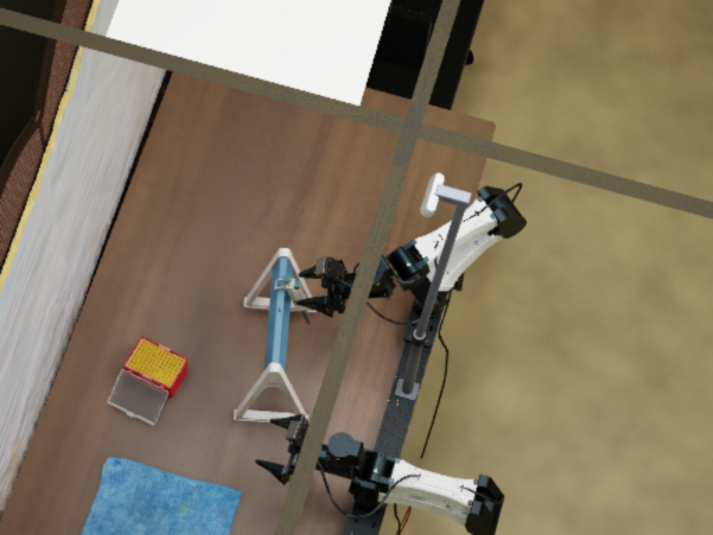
<question>From this vantage point, how far off is pixel x=467, y=383?
[1] 10ft [2] 33ft [3] 62ft [4] 18ft</question>
<answer>4</answer>
<question>Say the depth of pixel x=488, y=438.
[1] 18ft [2] 5ft [3] 10ft [4] 33ft</question>
<answer>1</answer>
<question>Which is the more faraway one, pixel x=532, y=401 or pixel x=32, y=452?
[1] pixel x=532, y=401 [2] pixel x=32, y=452</question>
<answer>1</answer>
<question>What is the depth value of pixel x=627, y=460?
[1] 9ft [2] 33ft [3] 62ft [4] 18ft</question>
<answer>4</answer>
<question>how about pixel x=81, y=134, is it farther than 10ft from the camera
[1] No [2] Yes</question>
<answer>2</answer>
